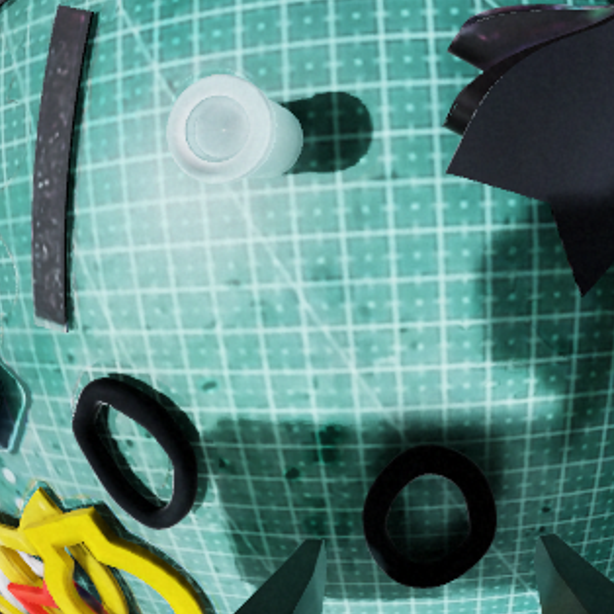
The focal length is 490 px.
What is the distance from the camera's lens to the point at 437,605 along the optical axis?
0.418 ft

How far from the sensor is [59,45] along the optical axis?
0.10 meters

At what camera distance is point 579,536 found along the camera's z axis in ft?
0.37

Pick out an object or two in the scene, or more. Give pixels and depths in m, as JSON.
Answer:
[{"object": "large black bow", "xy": [591, 126], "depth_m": 0.064}, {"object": "long black glitter strip", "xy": [73, 20], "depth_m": 0.095}, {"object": "black hair elastic", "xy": [466, 554], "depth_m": 0.110}]

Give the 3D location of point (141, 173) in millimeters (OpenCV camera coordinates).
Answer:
(-38, -29, 105)

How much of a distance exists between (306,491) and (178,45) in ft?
0.36

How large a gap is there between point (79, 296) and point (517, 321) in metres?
0.11

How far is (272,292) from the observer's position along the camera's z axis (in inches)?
4.19

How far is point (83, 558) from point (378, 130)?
0.536 ft

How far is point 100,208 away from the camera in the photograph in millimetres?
109

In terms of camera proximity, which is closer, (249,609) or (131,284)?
(249,609)

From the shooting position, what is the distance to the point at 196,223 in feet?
0.35

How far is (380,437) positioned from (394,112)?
73mm

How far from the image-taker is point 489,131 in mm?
67

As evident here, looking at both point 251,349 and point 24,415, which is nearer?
point 251,349

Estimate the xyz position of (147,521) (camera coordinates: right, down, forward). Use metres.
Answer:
(-0.047, 0.060, 0.125)

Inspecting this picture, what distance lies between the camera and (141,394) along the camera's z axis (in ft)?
0.38
